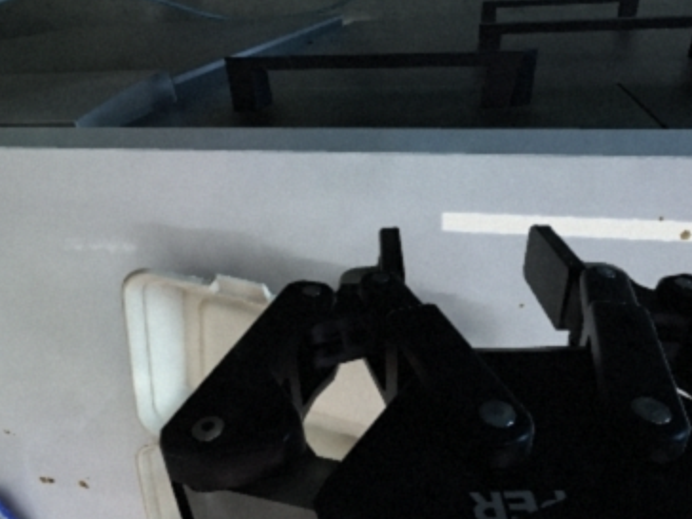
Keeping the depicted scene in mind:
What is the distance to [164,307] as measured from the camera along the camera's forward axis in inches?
12.22

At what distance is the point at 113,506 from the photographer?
0.530 metres

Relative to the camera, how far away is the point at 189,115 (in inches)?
14.97

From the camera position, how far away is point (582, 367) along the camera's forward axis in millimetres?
93

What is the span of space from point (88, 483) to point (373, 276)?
529 millimetres

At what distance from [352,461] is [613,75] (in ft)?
1.438

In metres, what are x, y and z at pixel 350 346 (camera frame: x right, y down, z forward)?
(0.002, 0.024, 0.125)

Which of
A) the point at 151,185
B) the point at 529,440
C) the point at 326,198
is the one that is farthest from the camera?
the point at 151,185

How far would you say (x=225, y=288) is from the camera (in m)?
0.271

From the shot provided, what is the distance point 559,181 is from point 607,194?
0.076 feet

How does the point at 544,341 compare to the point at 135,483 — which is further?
the point at 135,483

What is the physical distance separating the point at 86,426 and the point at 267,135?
0.347 metres

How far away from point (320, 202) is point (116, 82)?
240 millimetres

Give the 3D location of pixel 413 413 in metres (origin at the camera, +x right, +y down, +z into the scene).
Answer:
(0.013, 0.028, 0.085)

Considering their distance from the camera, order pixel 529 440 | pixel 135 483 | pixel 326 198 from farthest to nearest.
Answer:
pixel 135 483 → pixel 326 198 → pixel 529 440

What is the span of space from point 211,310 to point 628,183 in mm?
253

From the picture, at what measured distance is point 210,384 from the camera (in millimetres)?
91

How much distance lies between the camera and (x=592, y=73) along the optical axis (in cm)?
40.3

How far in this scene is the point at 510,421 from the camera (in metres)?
0.072

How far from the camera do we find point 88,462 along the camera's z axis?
0.487 meters

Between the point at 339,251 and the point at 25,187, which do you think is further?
the point at 25,187

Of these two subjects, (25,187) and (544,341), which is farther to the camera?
(25,187)

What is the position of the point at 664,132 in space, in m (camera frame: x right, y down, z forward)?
(0.160, -0.064, 0.221)
